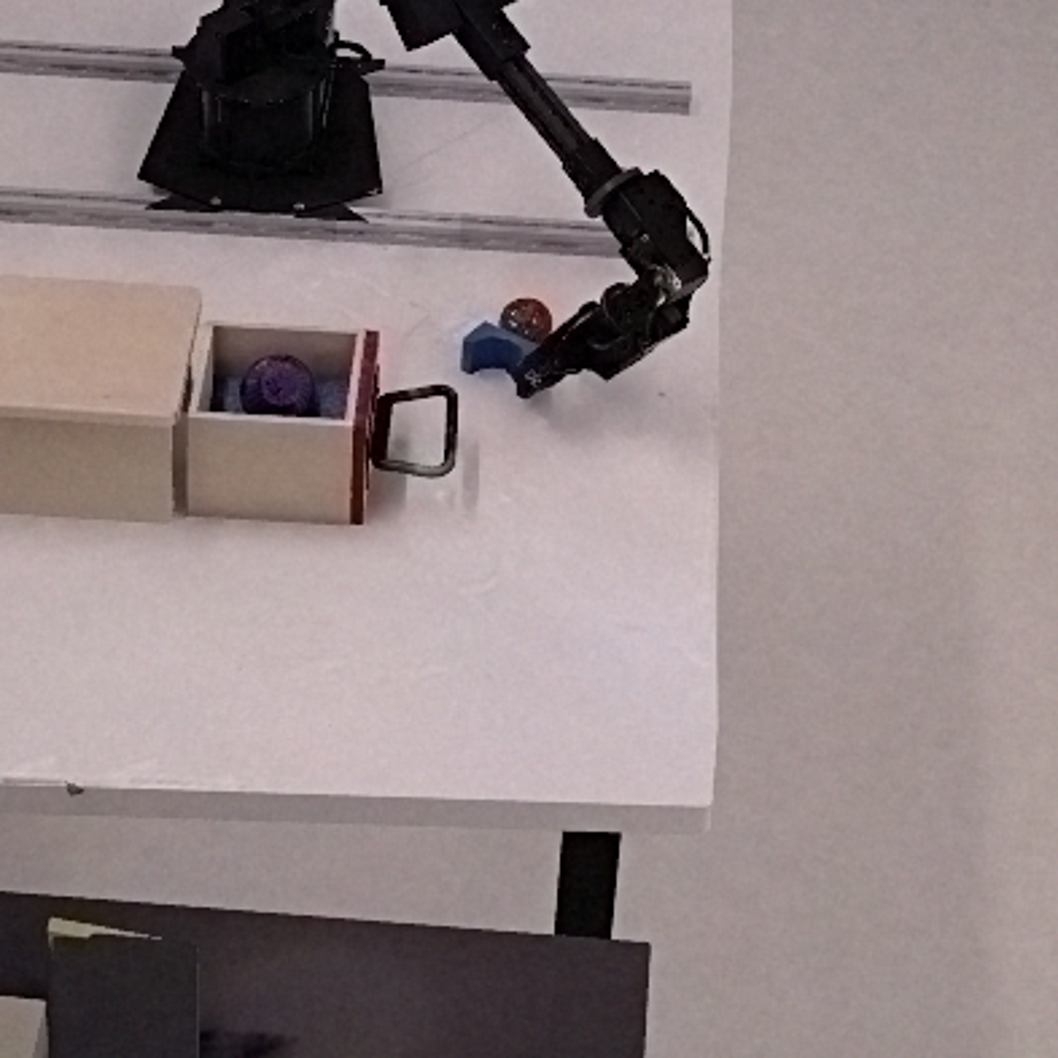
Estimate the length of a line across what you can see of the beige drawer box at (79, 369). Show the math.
True size: about 17.1 cm
Opposite edges: (70, 516), (85, 280)
Apparent size = sqrt((85 - 70)^2 + (516 - 280)^2) = 236 px
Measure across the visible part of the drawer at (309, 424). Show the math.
True size: about 19.4 cm
Opposite edges: (188, 418), (457, 433)
Apparent size = sqrt((457 - 188)^2 + (433 - 418)^2) = 269 px
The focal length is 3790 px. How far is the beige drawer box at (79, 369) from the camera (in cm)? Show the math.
Depth = focal length * true size / apparent size = 3790 * 17.1 / 236 = 274.6 cm
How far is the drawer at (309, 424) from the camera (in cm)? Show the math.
Depth = focal length * true size / apparent size = 3790 * 19.4 / 269 = 273.3 cm
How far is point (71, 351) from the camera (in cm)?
260.6
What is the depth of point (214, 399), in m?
2.679
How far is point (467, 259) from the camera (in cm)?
291.1
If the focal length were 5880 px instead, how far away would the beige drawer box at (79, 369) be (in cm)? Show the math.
Depth = focal length * true size / apparent size = 5880 * 17.1 / 236 = 426.1 cm
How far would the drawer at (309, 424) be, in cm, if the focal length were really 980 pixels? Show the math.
Depth = focal length * true size / apparent size = 980 * 19.4 / 269 = 70.7 cm
